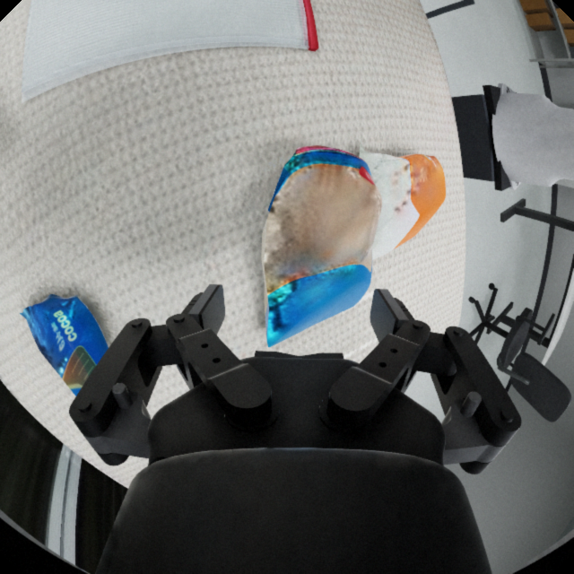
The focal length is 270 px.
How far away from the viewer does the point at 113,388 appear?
0.067m

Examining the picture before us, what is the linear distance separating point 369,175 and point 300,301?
0.108m

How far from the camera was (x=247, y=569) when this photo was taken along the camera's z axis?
0.015 metres

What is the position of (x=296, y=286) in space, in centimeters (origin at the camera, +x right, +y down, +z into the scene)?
(0.7, 0.0, 19.3)

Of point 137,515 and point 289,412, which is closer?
point 137,515

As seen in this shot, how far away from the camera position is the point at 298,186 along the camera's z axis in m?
0.160

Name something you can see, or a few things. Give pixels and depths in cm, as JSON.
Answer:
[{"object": "small blue snack packet", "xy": [65, 339], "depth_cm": 13.4}]

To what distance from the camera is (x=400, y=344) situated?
8.4cm

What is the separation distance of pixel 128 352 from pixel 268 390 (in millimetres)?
57

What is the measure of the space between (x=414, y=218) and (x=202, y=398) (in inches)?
9.00

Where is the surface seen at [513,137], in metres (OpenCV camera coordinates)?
(0.327, -0.216, 0.247)

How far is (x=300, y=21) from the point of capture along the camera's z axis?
0.144m

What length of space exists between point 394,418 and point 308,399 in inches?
0.97

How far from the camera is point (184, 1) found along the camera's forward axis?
0.351ft

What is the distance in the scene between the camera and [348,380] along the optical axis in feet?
0.217

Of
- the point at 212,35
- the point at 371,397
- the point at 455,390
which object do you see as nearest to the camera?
the point at 371,397

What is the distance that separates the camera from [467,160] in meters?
0.340

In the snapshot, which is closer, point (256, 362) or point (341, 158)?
point (256, 362)
